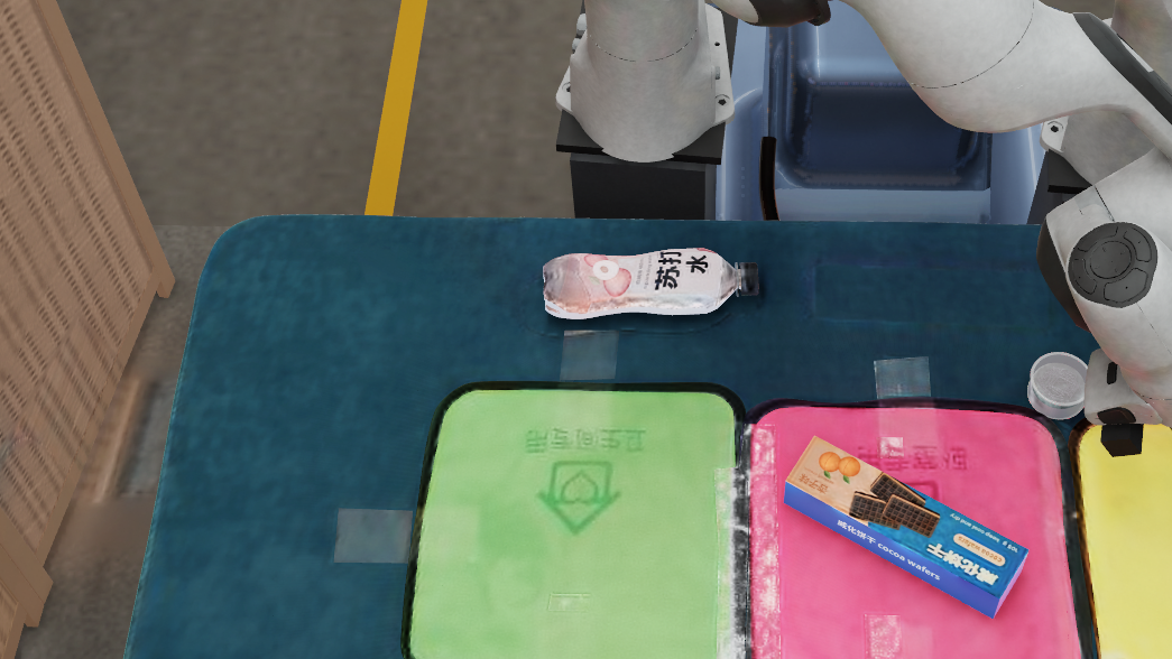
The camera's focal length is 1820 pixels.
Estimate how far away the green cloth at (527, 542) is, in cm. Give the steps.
Actual size ≈ 36.9 cm
Edges: (335, 542), (747, 542)
Apparent size = 747 - 335 = 412 px
Distance = focal length * actual size / apparent size = 1820 * 36.9 / 412 = 163.0 cm
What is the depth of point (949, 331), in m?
1.736
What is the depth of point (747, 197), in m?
2.258
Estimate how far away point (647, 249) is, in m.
1.800
